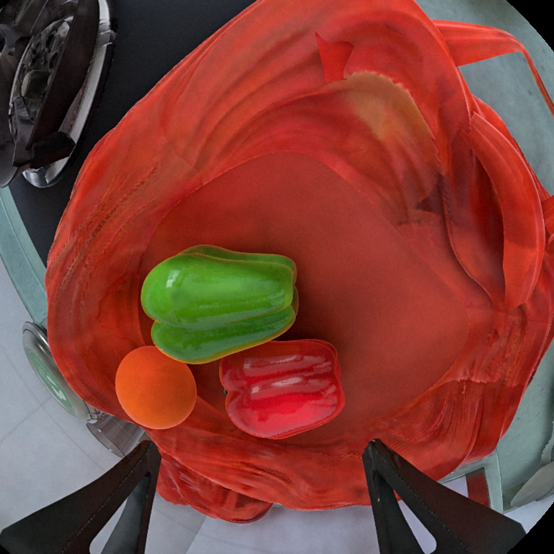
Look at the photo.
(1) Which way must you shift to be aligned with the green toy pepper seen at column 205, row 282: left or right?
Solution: Left.
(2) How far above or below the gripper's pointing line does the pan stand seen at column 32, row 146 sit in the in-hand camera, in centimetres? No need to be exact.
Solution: Up 16 centimetres.
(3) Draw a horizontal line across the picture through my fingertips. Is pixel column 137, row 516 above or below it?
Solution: Below.
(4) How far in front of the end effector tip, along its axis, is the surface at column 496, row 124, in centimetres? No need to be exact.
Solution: 4 centimetres.
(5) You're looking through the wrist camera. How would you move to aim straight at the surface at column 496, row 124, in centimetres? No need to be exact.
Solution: Right 13 centimetres and up 16 centimetres.
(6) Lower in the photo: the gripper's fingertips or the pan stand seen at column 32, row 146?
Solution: The gripper's fingertips.
